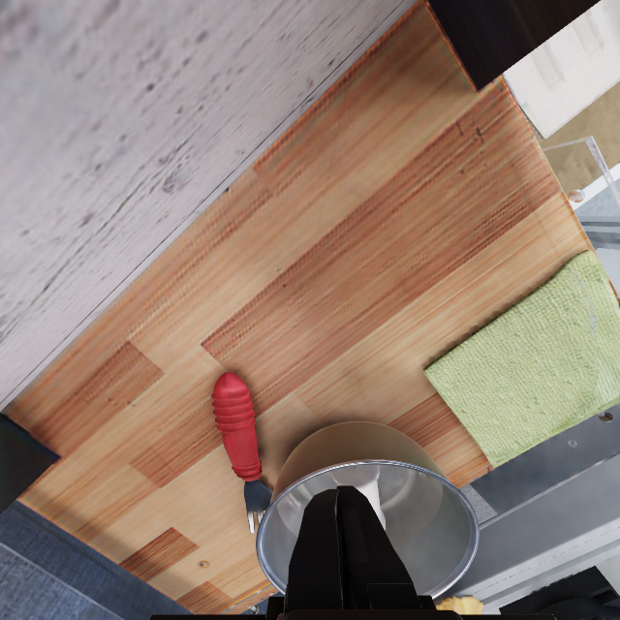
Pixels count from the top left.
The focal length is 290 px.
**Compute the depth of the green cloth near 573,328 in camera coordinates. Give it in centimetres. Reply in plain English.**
I'd estimate 16.1 cm.

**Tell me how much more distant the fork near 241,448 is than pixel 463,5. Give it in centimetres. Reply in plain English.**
Something like 6.8 cm.

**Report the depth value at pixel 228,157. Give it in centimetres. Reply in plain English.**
Approximately 11.1 cm.

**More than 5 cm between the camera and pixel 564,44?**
yes

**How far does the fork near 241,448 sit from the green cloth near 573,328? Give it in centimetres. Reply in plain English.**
I get 20.6 cm.

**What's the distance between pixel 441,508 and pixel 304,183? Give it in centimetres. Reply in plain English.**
Straight line: 21.3 cm.

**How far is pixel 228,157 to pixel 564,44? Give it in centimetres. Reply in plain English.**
About 15.5 cm apart.

